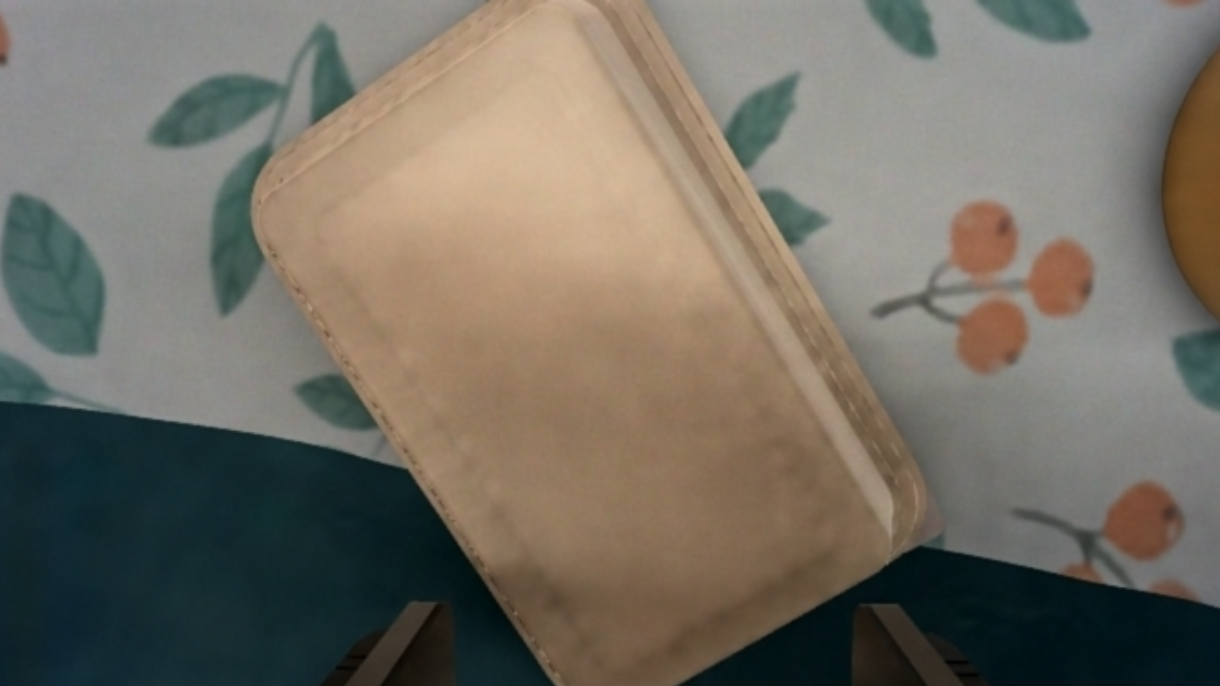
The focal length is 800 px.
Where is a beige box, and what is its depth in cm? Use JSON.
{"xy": [555, 188], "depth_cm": 16.6}
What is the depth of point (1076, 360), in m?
0.217
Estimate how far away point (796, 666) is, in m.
0.235
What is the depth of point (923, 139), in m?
0.210
